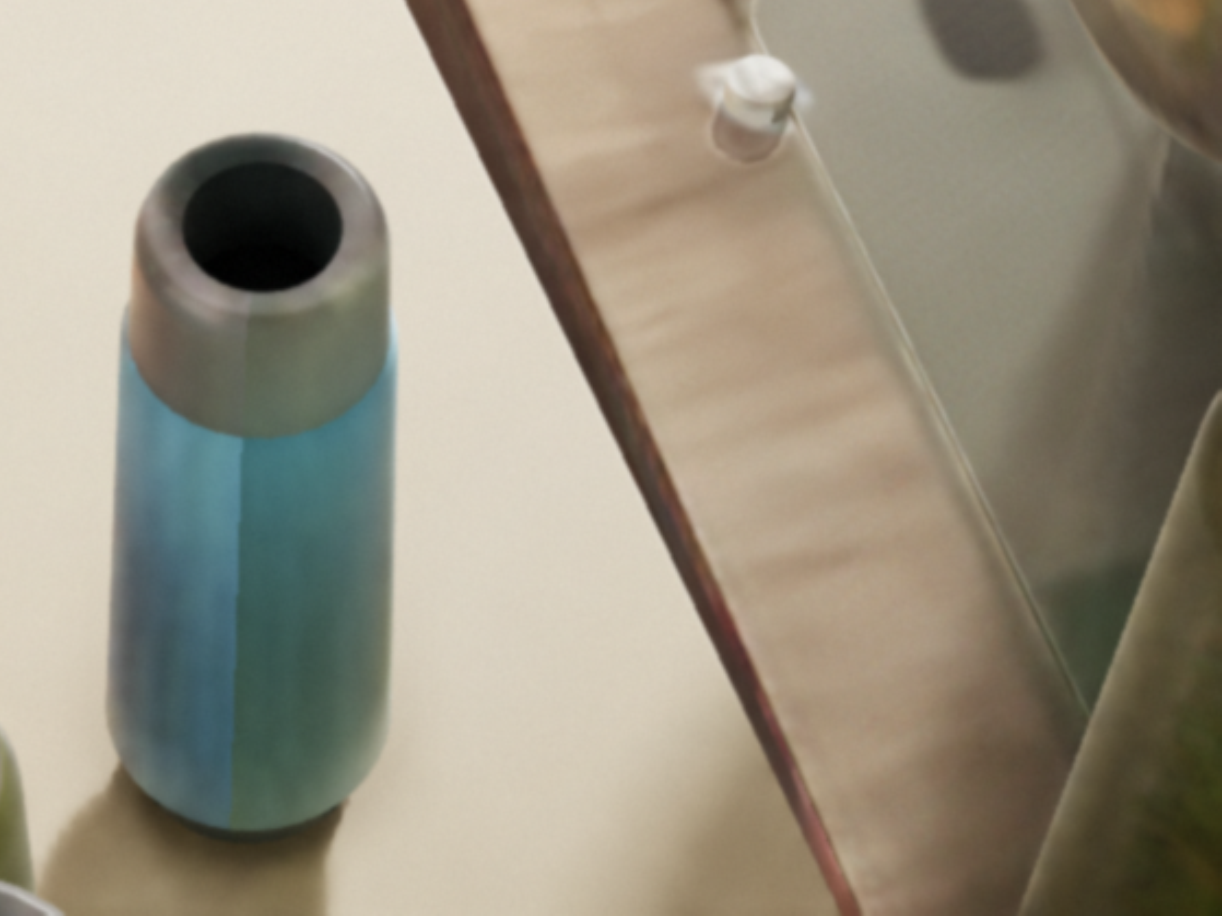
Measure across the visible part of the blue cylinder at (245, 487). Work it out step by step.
Real span ≈ 3.9 cm
Edge pixels: (113, 483), (395, 492)
Span in pixels = √((395 - 113)² + (492 - 483)²) = 282 px
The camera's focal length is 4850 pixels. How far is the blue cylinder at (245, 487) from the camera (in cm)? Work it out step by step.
Depth = focal length × real span / span in pixels = 4850 × 3.9 / 282 = 67.1 cm
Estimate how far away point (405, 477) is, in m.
0.784
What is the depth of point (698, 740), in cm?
75.5
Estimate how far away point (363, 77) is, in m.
0.832
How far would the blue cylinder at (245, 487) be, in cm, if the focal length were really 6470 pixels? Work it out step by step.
Depth = focal length × real span / span in pixels = 6470 × 3.9 / 282 = 89.5 cm
